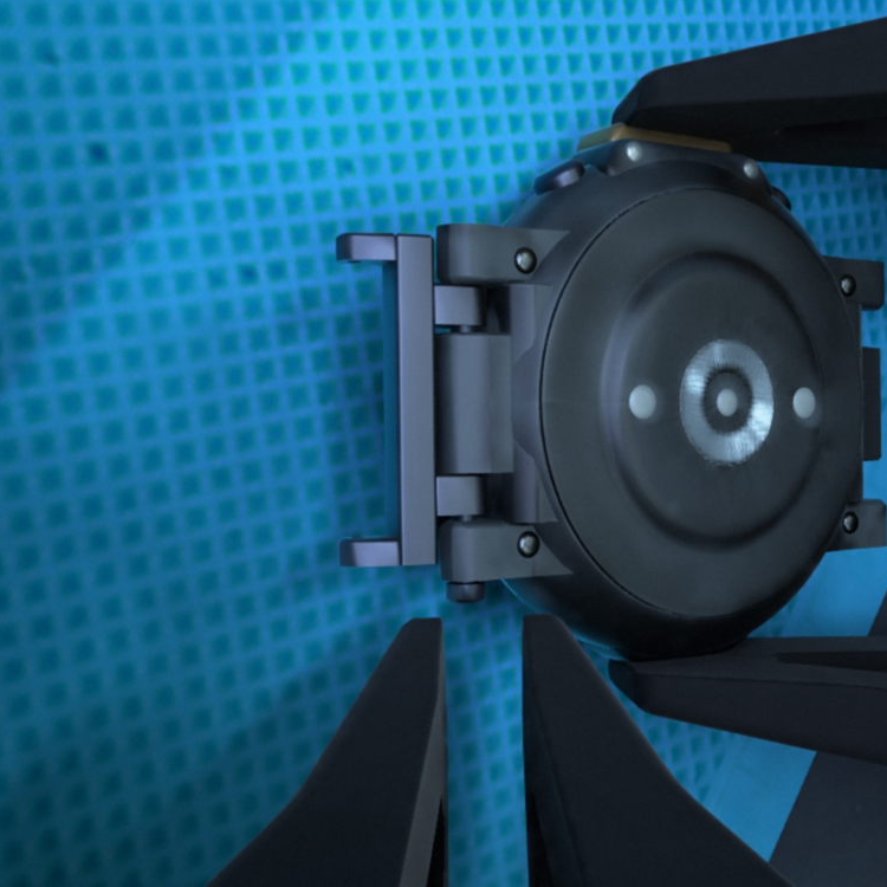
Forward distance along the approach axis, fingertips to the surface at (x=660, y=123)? About 0.029 m.
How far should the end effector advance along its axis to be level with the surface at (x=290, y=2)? About 0.044 m.
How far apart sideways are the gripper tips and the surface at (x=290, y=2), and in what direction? Left: 0.018 m.
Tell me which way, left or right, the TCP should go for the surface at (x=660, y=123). Right.
